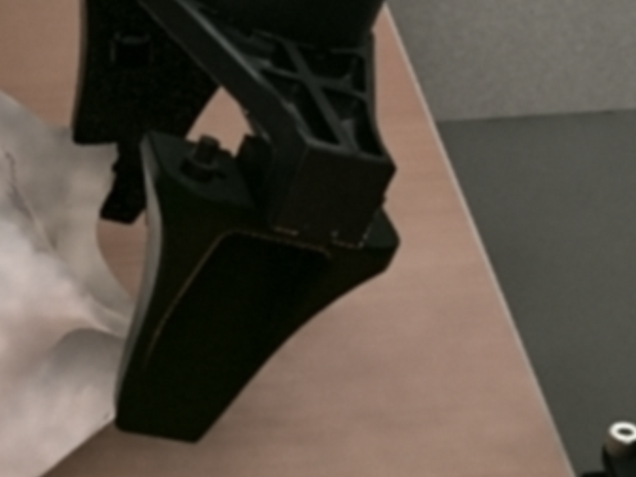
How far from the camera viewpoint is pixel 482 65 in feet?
2.624

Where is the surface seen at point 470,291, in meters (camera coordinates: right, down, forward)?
(0.044, 0.015, 0.452)

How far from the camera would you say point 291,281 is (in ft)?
1.125

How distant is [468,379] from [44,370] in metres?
0.113

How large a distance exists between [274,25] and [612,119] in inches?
20.16

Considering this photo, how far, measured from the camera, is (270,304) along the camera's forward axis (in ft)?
1.142

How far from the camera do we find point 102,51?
42.0 centimetres

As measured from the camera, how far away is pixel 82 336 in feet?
1.205

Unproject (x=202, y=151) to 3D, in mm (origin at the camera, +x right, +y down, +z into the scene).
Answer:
(-23, -17, 312)

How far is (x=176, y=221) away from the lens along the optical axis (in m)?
0.313

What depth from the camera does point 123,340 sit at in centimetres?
36.6

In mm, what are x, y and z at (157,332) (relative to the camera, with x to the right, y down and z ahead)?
(-34, 20, 343)

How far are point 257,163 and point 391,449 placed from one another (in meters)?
0.096

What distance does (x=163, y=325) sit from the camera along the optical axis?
0.344m

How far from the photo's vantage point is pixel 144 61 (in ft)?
1.158
